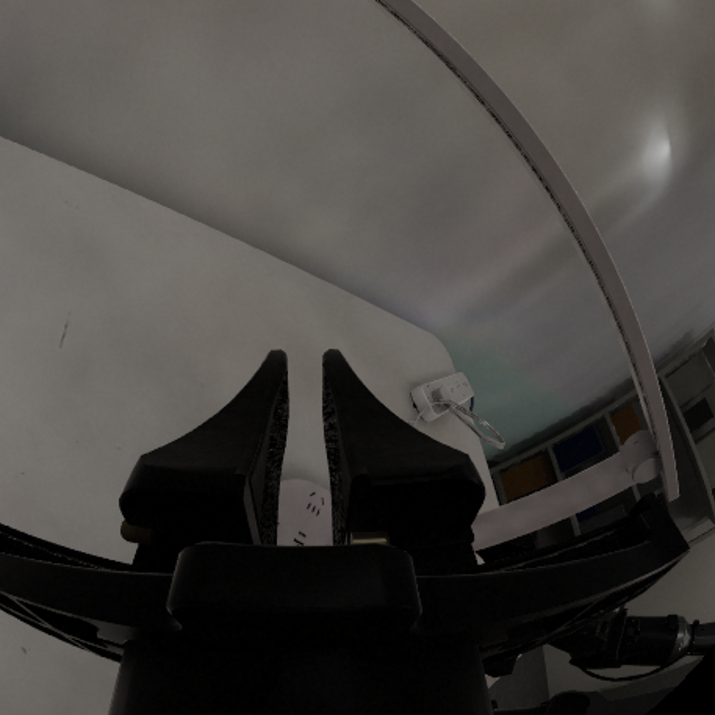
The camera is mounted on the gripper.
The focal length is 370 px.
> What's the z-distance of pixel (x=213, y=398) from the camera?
about 0.355 m
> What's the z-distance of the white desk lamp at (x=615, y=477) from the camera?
about 0.177 m
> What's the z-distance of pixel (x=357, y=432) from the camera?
about 0.071 m
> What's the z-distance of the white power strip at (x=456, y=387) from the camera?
about 0.751 m
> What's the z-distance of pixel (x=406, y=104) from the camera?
about 0.403 m
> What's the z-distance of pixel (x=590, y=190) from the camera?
about 0.594 m
